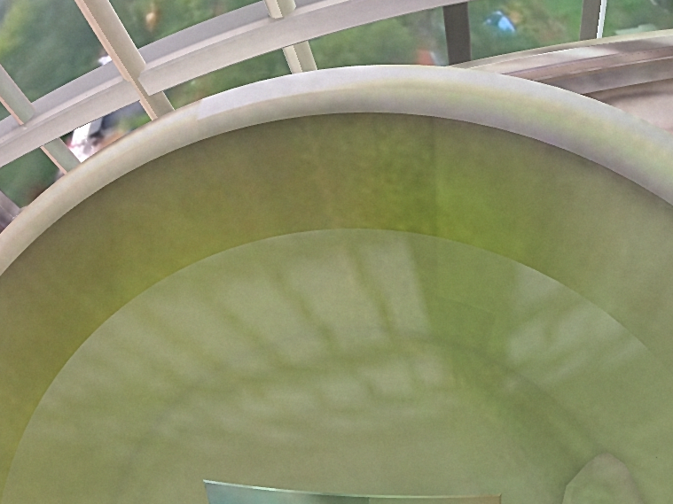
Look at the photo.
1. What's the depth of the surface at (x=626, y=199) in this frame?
4.6 in.
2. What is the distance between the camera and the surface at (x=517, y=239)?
6.1 in.
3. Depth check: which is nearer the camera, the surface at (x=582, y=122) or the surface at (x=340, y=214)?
The surface at (x=582, y=122).
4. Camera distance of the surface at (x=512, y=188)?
5.6 in.
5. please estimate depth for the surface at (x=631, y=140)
4.6 in.
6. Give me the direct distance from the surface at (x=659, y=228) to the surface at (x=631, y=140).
1.0 in.
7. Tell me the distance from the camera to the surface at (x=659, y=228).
4.4 in.
